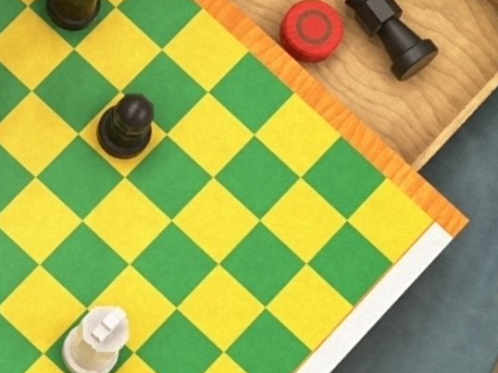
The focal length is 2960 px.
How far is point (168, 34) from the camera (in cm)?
122.6
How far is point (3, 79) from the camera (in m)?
1.208
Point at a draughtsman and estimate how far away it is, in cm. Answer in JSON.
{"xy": [305, 21], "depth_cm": 126.6}
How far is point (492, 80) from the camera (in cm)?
126.3
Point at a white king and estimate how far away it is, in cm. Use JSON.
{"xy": [96, 358], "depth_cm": 115.4}
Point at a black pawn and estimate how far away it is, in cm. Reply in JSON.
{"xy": [136, 118], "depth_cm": 117.8}
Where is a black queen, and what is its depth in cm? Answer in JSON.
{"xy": [375, 22], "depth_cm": 126.7}
